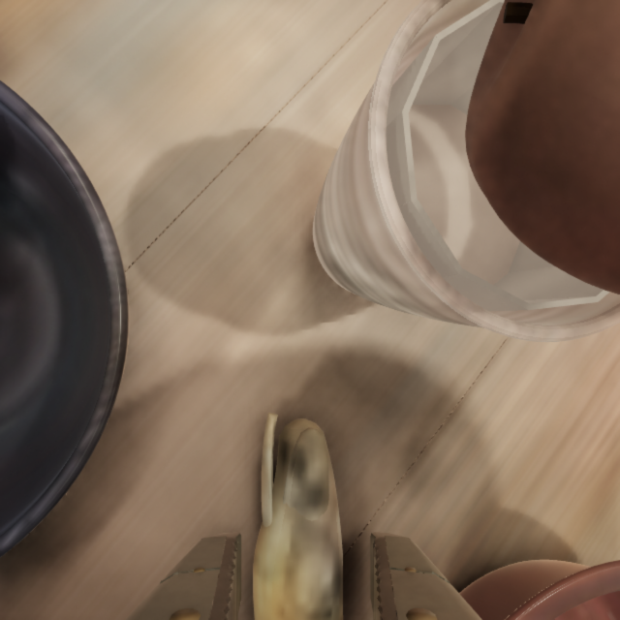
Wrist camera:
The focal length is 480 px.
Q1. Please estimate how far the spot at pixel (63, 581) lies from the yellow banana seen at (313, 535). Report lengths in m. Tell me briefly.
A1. I get 0.098 m.

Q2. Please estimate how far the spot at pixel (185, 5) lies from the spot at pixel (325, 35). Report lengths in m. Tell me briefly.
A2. I get 0.061 m.

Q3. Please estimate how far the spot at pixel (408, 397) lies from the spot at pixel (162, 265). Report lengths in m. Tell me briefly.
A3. I get 0.122 m.

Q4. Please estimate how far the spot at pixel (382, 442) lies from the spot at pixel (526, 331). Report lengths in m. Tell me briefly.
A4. I get 0.125 m.

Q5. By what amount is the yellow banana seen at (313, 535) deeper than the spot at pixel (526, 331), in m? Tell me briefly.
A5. Just about 0.075 m.

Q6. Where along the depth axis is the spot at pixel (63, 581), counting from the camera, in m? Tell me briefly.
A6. 0.185 m or so.

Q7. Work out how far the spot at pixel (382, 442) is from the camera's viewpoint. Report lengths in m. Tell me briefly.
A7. I'd estimate 0.216 m.

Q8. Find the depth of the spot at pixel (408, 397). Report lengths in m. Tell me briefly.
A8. Approximately 0.220 m.

